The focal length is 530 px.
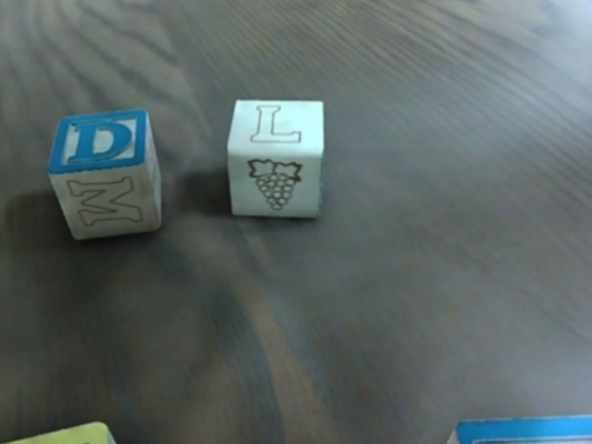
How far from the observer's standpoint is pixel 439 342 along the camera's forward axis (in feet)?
0.504

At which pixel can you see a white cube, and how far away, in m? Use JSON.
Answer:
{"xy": [278, 165], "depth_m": 0.167}

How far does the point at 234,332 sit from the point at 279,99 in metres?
0.123

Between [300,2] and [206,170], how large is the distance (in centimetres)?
16.1

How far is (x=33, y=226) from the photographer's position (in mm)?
180

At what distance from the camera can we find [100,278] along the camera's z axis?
0.165 meters

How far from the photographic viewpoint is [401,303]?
162 mm

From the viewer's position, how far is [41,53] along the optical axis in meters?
0.268

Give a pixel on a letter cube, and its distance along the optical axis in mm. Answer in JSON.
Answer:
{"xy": [118, 165], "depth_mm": 157}

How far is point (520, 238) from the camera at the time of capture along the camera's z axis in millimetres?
182

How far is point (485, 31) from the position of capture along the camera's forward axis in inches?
11.22

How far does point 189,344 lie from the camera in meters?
0.150

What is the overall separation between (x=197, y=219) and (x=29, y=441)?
0.315ft

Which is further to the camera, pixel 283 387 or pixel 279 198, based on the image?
pixel 279 198

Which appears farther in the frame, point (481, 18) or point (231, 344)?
point (481, 18)

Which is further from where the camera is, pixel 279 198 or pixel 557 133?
pixel 557 133

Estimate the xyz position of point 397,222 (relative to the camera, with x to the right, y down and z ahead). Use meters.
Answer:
(0.034, 0.000, 0.185)

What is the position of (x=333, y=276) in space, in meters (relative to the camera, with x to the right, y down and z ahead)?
(0.011, 0.017, 0.168)

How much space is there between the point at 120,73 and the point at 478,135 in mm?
169
